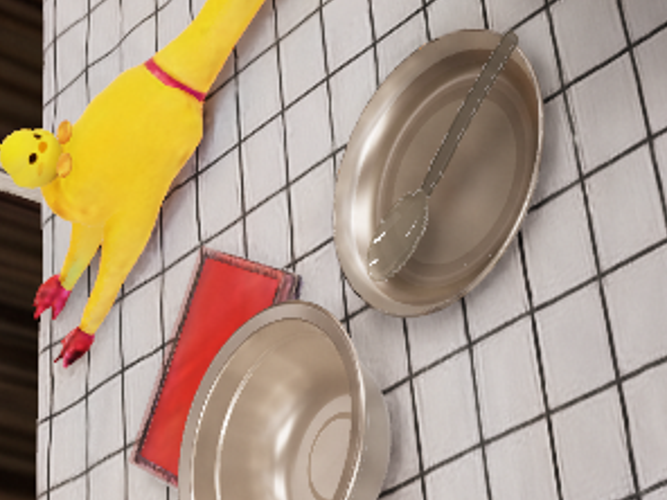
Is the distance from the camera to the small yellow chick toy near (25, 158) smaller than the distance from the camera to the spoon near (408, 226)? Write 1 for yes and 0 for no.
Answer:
0
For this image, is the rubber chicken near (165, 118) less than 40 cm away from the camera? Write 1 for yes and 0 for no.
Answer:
0
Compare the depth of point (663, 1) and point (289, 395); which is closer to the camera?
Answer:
Point (663, 1)
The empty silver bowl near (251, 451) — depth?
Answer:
77.4 cm
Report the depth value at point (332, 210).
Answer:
80.5 cm
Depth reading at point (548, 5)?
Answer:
72.1 cm
